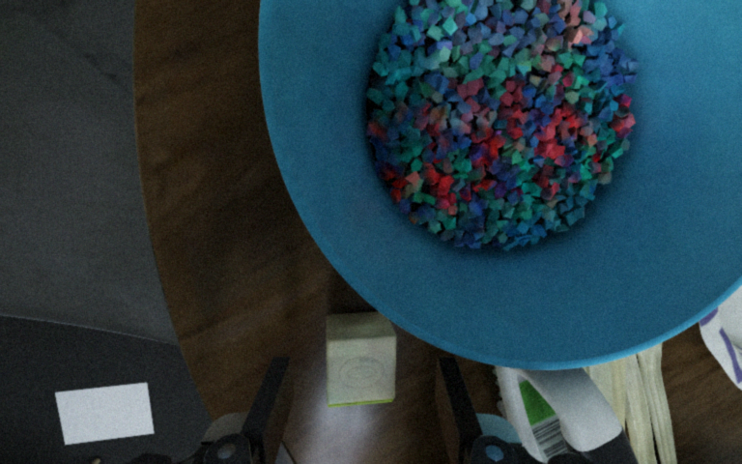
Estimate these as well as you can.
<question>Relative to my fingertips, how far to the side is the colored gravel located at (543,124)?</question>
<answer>It's 2.9 inches right.</answer>
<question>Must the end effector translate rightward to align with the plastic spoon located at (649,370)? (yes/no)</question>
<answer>Yes.</answer>
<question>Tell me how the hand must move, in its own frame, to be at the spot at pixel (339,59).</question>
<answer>To get to the spot at pixel (339,59): 0.3 inches left, 4.8 inches up and 0.4 inches forward.</answer>
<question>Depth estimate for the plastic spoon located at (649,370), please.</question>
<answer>Approximately 7.2 inches.</answer>
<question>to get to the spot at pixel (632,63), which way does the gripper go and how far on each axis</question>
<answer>To get to the spot at pixel (632,63): 4.4 inches right, 4.9 inches up and 1.4 inches forward.</answer>
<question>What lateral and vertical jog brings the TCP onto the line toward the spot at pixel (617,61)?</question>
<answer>4.2 inches right and 5.0 inches up, then it's aligned.</answer>
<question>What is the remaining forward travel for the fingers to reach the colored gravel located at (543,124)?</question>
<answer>Looks like 1.0 inches.</answer>
